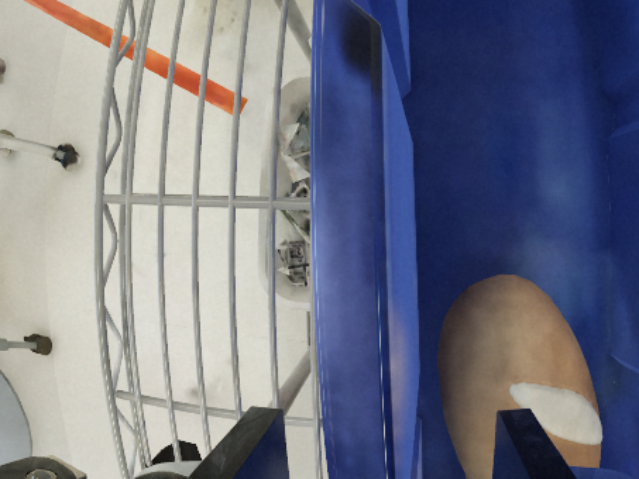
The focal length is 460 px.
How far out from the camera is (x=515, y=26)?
0.184 metres

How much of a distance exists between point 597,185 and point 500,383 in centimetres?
10.8

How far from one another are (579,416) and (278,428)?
0.108 m

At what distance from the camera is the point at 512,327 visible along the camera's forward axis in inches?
5.80

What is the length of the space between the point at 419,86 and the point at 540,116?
2.29 inches

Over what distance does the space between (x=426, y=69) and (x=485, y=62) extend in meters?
0.028

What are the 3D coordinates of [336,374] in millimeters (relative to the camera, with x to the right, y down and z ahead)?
(2, 22, 73)

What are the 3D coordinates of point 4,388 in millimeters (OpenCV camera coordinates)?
(-950, 457, 1112)

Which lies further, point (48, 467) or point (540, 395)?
point (540, 395)

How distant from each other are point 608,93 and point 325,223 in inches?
7.10

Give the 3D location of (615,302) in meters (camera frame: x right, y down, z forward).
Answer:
(0.135, 0.033, 0.179)

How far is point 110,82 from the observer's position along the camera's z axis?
22.4 cm

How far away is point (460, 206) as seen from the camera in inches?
7.64

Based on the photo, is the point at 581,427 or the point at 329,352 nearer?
the point at 329,352

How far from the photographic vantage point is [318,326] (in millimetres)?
73

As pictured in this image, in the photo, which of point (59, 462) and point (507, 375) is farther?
point (507, 375)

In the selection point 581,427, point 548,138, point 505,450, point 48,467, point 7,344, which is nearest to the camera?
point 48,467

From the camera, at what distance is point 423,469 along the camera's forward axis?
0.670 feet

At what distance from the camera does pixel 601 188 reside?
0.182m

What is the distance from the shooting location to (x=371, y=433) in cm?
7.2

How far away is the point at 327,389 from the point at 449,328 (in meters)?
0.104

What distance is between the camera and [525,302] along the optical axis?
0.151 metres

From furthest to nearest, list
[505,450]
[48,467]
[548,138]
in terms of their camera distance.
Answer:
1. [548,138]
2. [505,450]
3. [48,467]
